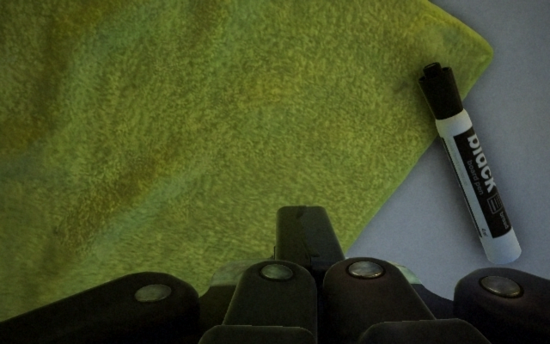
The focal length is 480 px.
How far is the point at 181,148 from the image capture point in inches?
10.81

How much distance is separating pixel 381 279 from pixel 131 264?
25.0 cm

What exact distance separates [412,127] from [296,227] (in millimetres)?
188

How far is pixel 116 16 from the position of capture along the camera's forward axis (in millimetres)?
256

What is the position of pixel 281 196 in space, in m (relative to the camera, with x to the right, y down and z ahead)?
(0.004, 0.014, 0.280)

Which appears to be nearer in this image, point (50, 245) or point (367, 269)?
point (367, 269)

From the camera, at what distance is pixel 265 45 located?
26.0 cm

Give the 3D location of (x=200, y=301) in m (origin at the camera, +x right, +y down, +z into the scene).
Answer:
(-0.011, 0.020, 0.074)

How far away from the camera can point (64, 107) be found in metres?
0.27

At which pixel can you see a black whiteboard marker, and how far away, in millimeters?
(457, 137), 252 millimeters

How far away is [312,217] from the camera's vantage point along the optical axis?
0.10m

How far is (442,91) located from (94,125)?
0.19m

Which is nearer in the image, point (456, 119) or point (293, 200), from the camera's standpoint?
point (456, 119)

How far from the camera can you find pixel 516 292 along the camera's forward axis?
0.208ft

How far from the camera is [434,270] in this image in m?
0.29

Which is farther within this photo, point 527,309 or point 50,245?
point 50,245

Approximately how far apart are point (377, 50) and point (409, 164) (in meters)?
0.07

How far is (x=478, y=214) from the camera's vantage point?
0.27 meters
